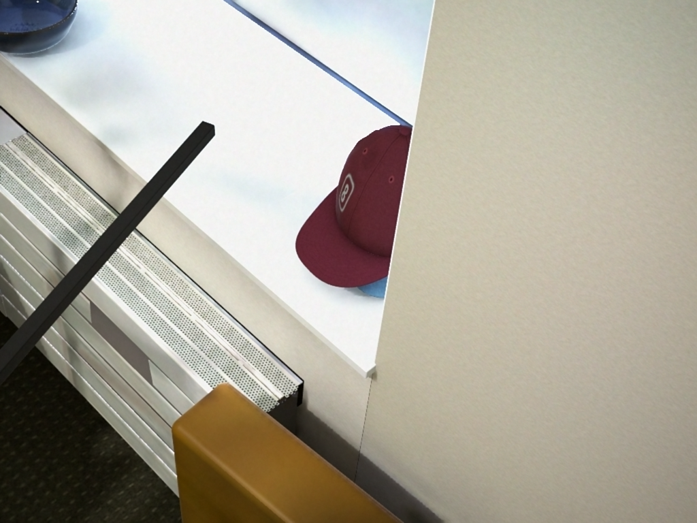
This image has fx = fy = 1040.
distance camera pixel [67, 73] 1.74 m from the camera.
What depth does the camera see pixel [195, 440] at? It's 1.38 m away.
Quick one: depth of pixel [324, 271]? It's about 1.42 m away.
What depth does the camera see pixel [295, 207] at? About 1.58 m.
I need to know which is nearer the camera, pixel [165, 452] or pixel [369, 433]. Going with pixel [369, 433].
